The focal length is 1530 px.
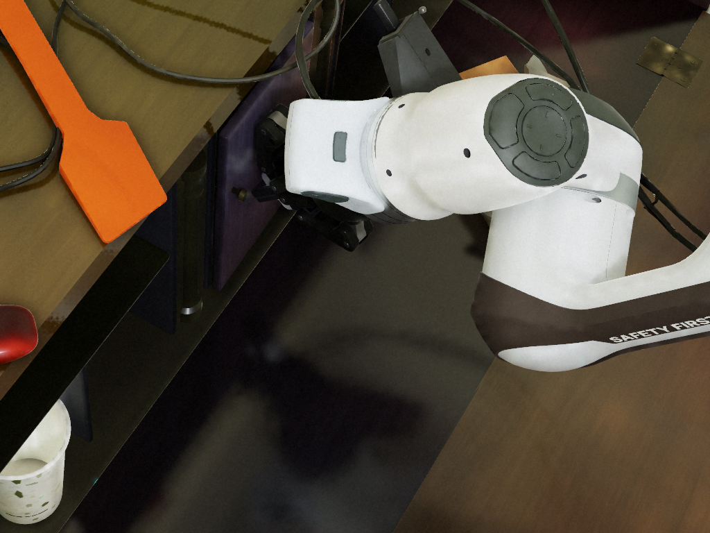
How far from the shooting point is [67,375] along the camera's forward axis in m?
1.104

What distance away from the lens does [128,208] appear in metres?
1.045

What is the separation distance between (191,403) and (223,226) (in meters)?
0.151

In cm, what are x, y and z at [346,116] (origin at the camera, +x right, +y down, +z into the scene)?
(-0.6, -10.2, 104.3)

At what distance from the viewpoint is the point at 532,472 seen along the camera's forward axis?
125.6 cm

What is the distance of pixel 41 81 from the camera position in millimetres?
1085

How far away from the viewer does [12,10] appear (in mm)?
1113

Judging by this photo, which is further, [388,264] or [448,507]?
[388,264]

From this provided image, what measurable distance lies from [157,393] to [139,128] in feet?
0.846

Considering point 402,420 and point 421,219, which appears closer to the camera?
point 421,219

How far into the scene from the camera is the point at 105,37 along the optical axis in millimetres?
1131

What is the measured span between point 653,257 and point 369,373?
292 mm

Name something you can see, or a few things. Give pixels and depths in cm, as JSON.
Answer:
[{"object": "orange spatula", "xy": [117, 191], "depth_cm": 105.0}, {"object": "black cable", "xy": [135, 56], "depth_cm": 111.7}]

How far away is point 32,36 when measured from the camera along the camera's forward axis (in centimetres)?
110.4

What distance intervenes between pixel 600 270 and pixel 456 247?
366 millimetres

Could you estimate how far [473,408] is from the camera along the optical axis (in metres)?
1.279

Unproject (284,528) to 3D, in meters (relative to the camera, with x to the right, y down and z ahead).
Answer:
(-0.055, 0.206, 1.204)
